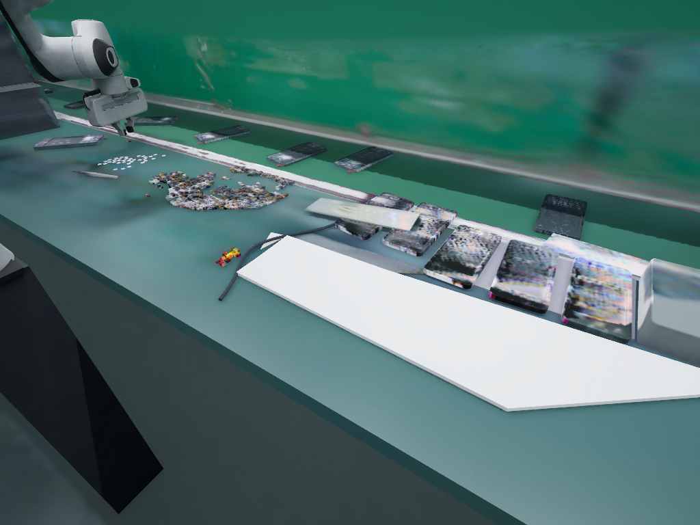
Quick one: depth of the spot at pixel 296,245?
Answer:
67 centimetres.
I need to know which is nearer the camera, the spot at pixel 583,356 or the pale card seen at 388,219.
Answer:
The spot at pixel 583,356.
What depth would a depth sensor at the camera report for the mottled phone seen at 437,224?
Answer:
72 centimetres.
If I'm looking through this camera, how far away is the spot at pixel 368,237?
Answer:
70 centimetres.
